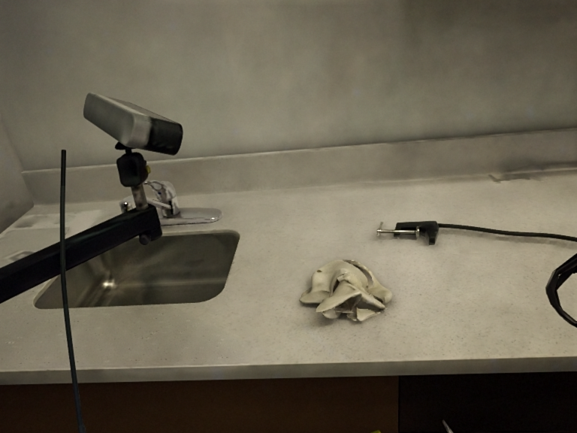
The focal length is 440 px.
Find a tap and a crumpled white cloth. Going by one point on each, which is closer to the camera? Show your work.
Tap: at (173, 204), depth ≈ 106.8 cm
Crumpled white cloth: at (348, 286), depth ≈ 70.6 cm
Comparison: 70.6 < 106.8
Closer to the camera: crumpled white cloth
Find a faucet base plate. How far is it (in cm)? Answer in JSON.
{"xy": [185, 216], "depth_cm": 107.0}
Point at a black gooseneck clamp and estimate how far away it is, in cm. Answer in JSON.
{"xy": [429, 233], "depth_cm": 88.2}
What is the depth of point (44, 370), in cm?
69.0
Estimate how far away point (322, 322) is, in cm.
72.0
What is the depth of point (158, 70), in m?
1.088
